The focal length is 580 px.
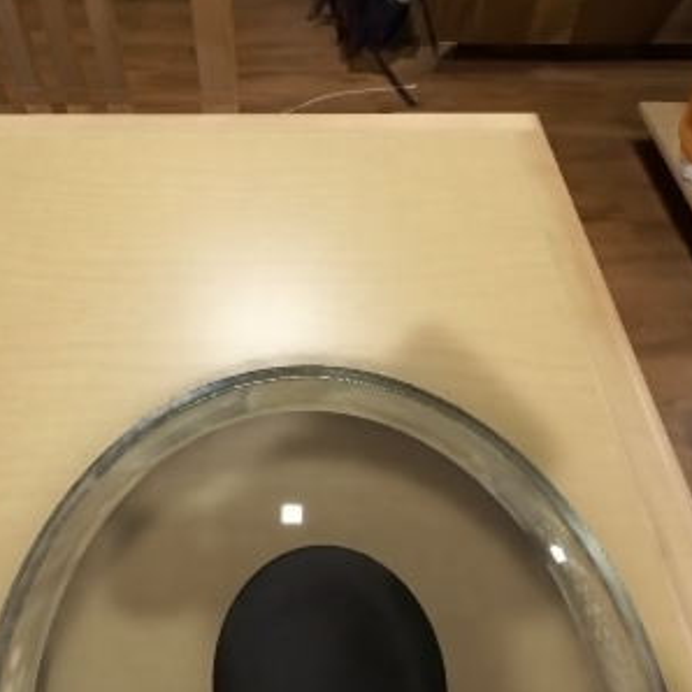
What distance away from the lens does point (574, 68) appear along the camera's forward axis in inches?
65.17

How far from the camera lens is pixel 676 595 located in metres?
0.253

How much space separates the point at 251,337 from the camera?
0.926 feet

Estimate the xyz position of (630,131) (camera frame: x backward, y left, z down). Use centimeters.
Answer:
(-154.1, -72.6, -59.7)

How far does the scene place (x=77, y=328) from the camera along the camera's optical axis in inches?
10.79

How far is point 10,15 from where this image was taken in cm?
44.8

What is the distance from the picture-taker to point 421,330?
0.965 feet

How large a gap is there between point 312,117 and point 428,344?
177 millimetres

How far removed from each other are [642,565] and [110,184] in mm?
315

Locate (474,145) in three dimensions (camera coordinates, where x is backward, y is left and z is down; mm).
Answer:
(-360, -78, -134)

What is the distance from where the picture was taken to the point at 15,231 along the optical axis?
296 millimetres

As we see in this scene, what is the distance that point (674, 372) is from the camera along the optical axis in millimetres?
1214

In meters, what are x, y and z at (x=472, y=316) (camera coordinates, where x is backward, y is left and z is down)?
(-0.301, -0.059, -0.022)

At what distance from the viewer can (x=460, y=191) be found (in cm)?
34.0

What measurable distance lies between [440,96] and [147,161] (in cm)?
141.4

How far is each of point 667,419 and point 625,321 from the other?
20.3cm
